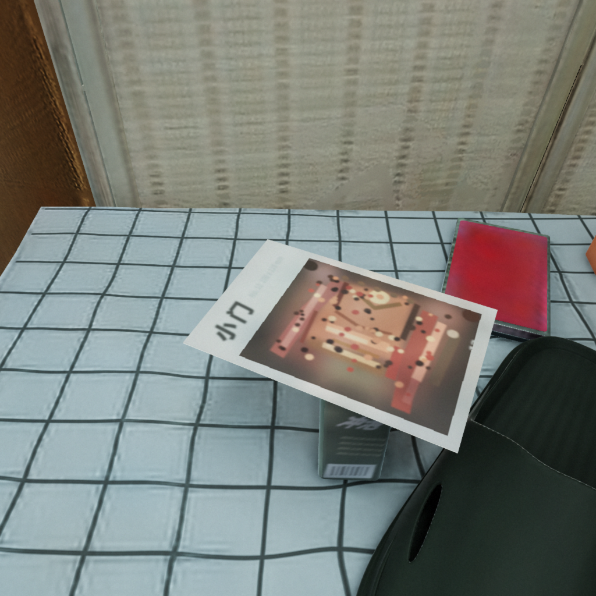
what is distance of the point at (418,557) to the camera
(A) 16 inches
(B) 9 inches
B
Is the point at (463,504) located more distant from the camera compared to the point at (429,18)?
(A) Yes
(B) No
B
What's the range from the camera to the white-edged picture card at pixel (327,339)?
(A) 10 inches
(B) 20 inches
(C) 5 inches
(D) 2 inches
A
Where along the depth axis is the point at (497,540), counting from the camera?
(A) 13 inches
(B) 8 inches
B
